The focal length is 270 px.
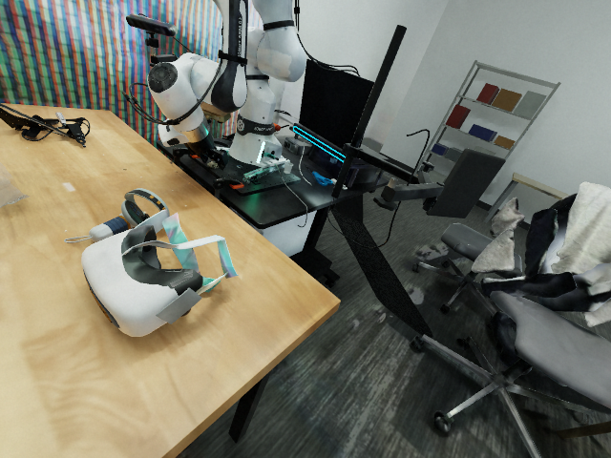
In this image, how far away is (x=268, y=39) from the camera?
2.425 ft

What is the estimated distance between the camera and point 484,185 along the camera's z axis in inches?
76.46

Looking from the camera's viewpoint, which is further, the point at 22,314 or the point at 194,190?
the point at 194,190

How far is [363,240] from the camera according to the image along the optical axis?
2329 millimetres

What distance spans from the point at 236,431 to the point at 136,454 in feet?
2.389

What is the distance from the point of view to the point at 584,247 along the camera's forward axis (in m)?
1.107

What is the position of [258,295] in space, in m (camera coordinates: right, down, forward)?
(-0.093, 0.130, 0.525)

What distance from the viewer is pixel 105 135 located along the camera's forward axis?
35.23 inches

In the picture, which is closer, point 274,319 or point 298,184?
point 274,319

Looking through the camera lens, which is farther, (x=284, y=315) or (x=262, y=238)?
(x=262, y=238)

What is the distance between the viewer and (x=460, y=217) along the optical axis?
2072 mm

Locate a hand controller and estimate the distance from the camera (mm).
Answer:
(123, 224), 535 mm

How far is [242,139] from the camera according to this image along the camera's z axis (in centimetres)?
91.1

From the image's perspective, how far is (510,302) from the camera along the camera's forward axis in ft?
3.904

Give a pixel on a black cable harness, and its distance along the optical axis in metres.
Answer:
[76, 134], 0.779 metres

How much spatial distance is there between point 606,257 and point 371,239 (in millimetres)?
1478

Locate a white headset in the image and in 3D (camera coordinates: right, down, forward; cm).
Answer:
(136, 264), at (-24.3, 5.1, 38.2)

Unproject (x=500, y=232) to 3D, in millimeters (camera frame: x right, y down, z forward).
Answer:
(887, 15, 1213)

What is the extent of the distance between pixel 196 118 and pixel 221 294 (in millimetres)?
452

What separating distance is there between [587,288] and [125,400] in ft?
5.430
